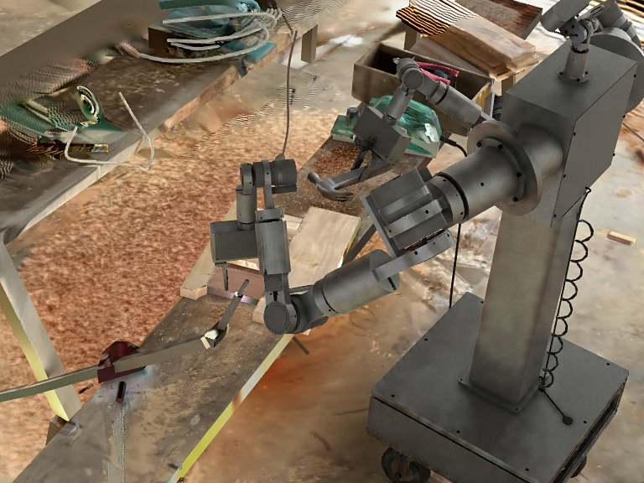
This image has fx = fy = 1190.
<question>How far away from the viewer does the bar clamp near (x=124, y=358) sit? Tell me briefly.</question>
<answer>Depth: 2.70 m.</answer>
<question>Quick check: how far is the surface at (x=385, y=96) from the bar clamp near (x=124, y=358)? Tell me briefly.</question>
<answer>About 1.26 m.</answer>
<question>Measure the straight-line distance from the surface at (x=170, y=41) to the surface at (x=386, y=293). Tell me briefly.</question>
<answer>1.51 m</answer>
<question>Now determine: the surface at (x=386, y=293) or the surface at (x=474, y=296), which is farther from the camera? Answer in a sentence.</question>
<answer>The surface at (x=474, y=296) is further away.</answer>
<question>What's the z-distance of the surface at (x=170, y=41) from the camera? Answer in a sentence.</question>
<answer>I'd say 3.67 m.</answer>
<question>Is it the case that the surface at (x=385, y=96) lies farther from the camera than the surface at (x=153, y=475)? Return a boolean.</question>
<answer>true</answer>
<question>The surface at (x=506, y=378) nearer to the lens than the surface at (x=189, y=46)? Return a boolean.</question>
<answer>true</answer>
